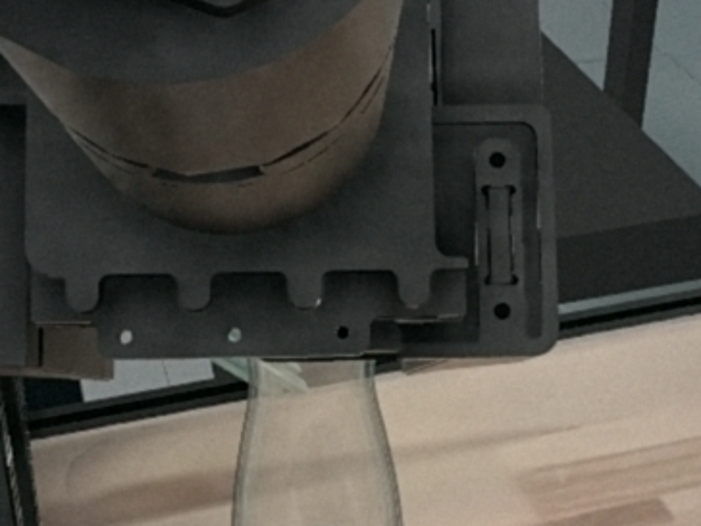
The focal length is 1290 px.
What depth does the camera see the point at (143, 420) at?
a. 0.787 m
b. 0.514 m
b
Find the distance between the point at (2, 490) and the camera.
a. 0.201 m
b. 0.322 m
b
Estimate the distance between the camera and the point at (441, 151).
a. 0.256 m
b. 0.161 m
a
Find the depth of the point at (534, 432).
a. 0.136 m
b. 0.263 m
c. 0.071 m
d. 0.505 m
d
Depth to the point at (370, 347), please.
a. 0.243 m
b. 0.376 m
a
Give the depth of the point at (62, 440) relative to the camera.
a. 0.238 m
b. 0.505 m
b
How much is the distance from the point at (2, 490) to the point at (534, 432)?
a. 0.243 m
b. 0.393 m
a
